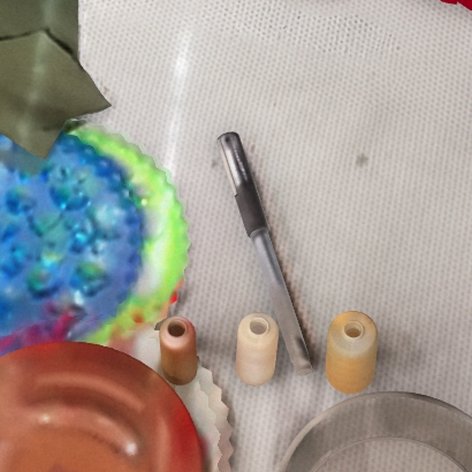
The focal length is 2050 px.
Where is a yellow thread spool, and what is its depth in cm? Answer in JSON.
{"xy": [355, 377], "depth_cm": 106.7}
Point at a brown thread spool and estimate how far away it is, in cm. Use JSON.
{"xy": [183, 366], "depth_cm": 107.3}
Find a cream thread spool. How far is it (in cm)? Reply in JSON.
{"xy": [251, 329], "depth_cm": 106.0}
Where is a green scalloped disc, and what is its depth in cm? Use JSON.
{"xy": [159, 264], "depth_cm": 113.3}
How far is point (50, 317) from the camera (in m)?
1.119
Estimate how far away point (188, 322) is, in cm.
105.7
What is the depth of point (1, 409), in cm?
108.7
